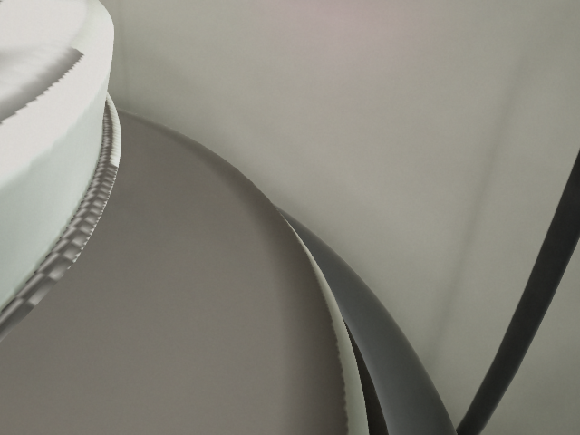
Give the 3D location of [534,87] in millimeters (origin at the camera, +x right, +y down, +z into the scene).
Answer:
(91, -48, 200)

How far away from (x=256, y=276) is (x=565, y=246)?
7.5cm

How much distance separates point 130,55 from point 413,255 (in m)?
0.187

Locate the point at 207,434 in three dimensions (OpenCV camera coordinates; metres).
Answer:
(-0.013, 0.034, 0.083)

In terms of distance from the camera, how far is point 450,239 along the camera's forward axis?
245 millimetres

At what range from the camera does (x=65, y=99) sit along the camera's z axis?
0.102m

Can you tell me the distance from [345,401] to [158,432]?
34 mm

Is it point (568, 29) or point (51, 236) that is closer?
point (51, 236)

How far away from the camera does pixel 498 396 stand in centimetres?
16.6

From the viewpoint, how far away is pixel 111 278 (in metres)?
0.109

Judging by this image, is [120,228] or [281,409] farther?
[120,228]

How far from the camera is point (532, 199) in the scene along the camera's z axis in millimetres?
218

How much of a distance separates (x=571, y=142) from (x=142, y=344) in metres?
0.177

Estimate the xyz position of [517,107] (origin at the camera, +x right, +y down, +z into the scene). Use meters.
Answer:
(0.087, -0.042, 0.206)

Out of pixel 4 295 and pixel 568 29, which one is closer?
pixel 4 295

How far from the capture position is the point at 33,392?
0.083 meters

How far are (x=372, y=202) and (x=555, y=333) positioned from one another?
0.100 meters

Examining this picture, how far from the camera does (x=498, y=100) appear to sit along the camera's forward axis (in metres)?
0.209

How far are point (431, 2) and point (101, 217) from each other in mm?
151

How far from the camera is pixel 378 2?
0.216m

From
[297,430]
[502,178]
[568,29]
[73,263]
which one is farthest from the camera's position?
[502,178]

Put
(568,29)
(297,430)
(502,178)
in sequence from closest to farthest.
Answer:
(297,430) < (568,29) < (502,178)

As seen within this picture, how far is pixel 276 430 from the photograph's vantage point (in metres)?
0.085
